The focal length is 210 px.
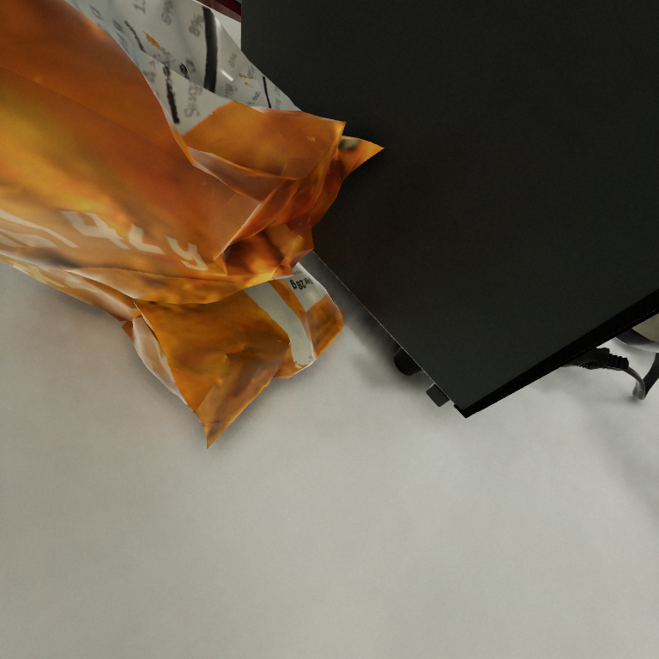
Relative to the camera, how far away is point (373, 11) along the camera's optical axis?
7.2cm

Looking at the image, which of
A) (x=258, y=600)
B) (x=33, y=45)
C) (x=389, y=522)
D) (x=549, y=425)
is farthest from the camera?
(x=549, y=425)

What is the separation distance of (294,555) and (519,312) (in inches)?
4.27

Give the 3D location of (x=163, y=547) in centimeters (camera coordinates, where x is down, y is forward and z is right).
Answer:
(6.2, 6.1, -4.8)

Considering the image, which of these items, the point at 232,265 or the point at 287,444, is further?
the point at 287,444

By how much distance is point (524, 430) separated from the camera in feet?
0.45

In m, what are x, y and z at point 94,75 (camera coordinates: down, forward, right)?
(-0.031, 0.026, -0.029)

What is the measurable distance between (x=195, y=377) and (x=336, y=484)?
0.221 ft

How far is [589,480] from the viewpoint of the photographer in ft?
0.43

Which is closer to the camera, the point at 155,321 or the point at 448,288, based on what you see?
the point at 155,321

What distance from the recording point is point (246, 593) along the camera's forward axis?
6.1 centimetres

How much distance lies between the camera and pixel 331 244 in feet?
0.40

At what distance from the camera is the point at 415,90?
71mm

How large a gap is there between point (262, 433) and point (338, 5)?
16.6 centimetres

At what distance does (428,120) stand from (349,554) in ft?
0.49

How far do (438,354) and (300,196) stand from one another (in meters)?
0.09

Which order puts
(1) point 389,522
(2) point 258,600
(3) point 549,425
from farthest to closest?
(3) point 549,425, (1) point 389,522, (2) point 258,600

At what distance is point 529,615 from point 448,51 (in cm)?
19.5

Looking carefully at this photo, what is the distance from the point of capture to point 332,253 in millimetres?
124

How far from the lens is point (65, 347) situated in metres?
0.08

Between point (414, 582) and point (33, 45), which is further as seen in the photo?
point (414, 582)

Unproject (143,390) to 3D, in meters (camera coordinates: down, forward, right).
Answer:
(0.023, 0.081, -0.071)

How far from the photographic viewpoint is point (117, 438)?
0.07 metres
